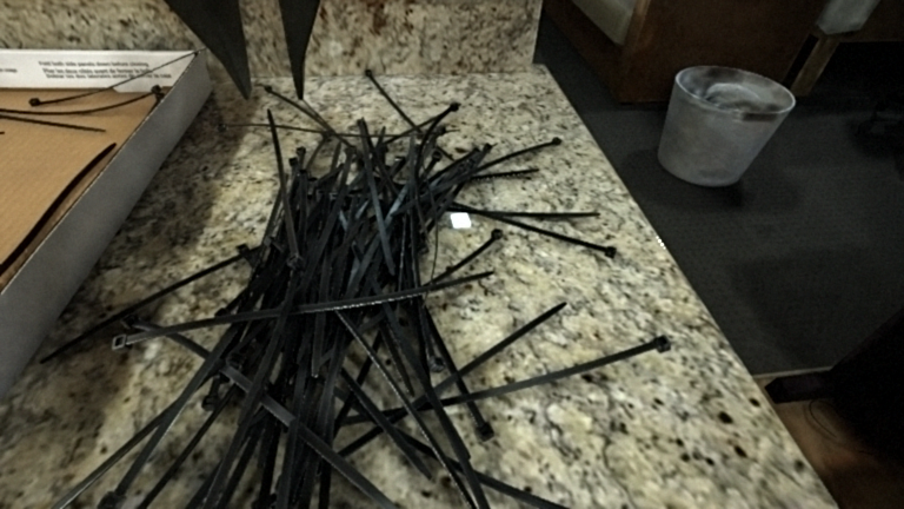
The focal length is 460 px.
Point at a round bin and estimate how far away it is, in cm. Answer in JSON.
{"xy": [728, 138], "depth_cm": 169.5}
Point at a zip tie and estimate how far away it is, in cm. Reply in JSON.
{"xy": [18, 249], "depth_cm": 29.6}
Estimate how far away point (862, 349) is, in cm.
108.6
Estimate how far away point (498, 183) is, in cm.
37.9
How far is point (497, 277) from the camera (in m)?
0.305
